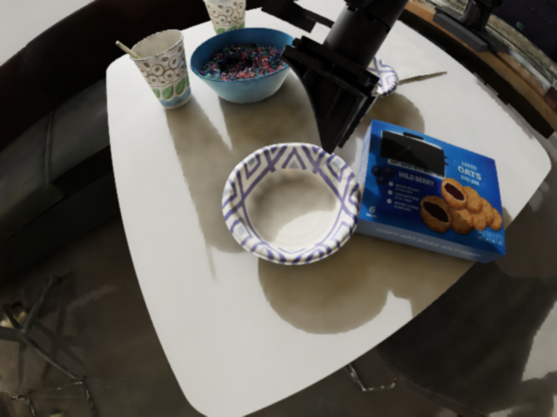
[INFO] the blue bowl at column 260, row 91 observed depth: 14.5 inches
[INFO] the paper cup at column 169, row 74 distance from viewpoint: 13.2 inches
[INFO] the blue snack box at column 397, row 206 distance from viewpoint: 10.5 inches
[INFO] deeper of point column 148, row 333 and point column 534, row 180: point column 148, row 333
